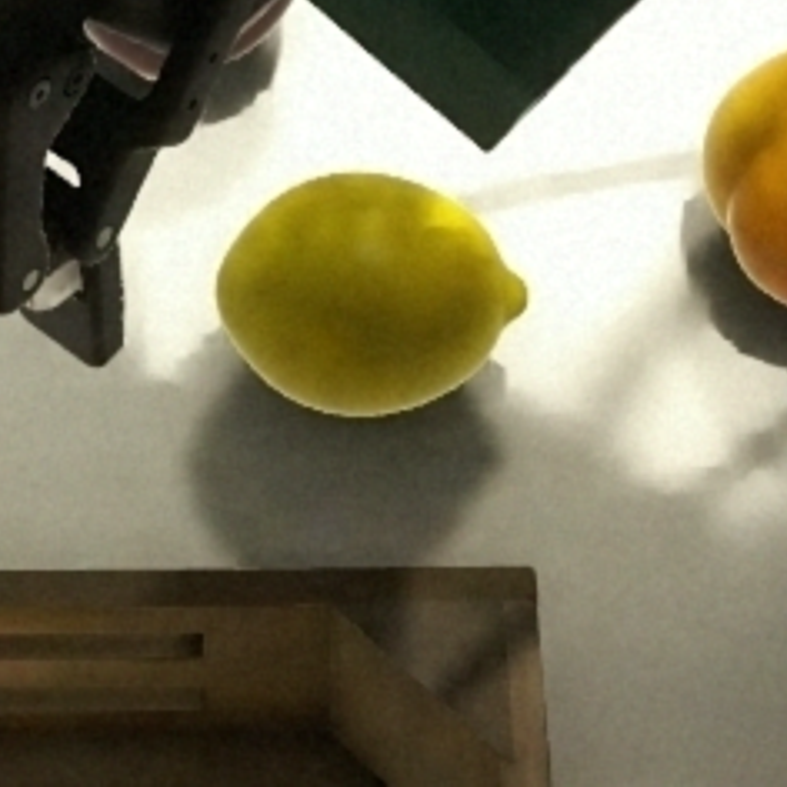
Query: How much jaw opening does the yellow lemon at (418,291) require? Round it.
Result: 5 centimetres
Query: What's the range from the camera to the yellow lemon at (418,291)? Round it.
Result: 72 centimetres
